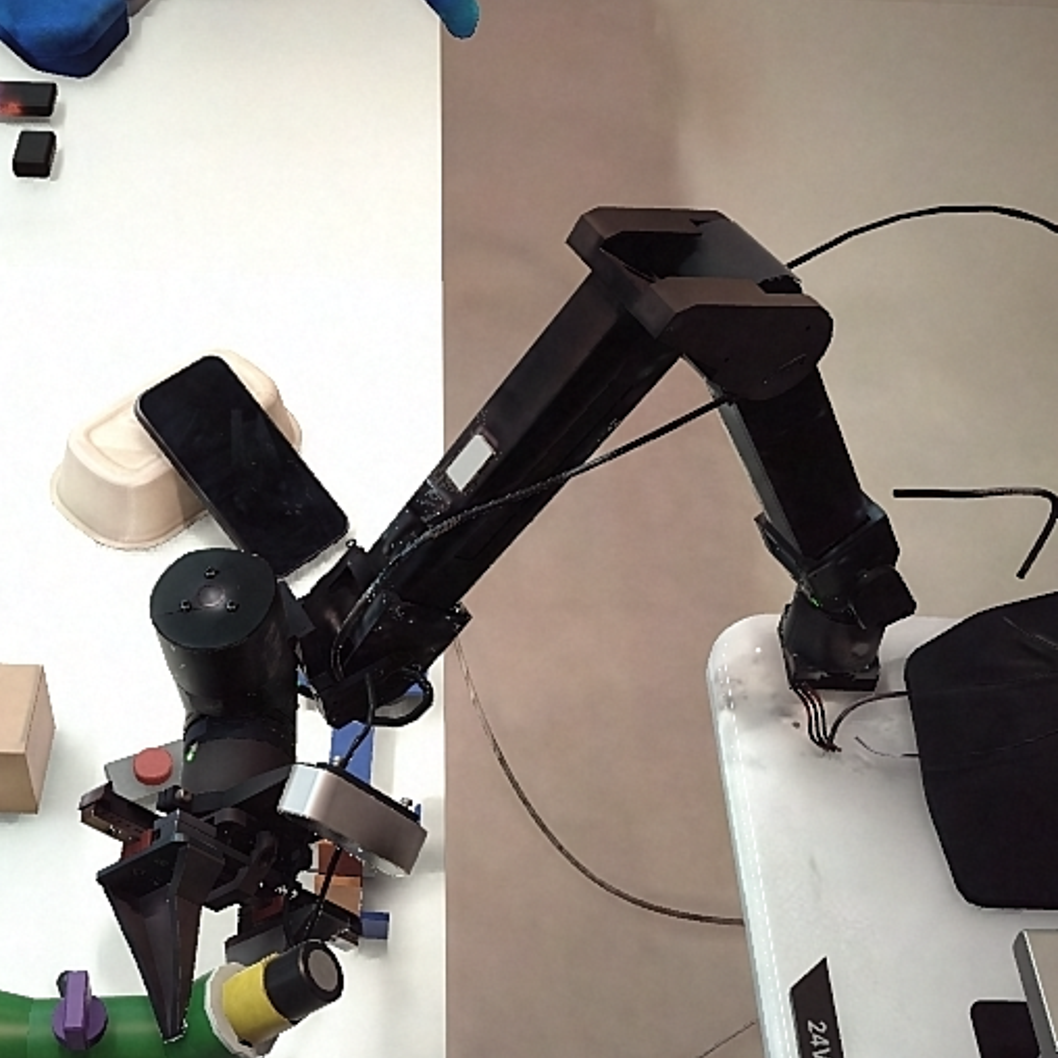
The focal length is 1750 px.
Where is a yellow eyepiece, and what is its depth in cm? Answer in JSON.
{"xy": [265, 992], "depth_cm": 74.4}
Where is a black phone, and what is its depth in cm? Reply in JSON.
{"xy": [209, 430], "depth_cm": 121.2}
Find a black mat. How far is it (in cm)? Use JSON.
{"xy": [971, 804], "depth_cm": 107.0}
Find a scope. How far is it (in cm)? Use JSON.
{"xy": [76, 1054], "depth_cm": 76.1}
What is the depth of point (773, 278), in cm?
83.2
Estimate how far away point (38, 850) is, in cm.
104.4
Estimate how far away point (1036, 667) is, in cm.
114.6
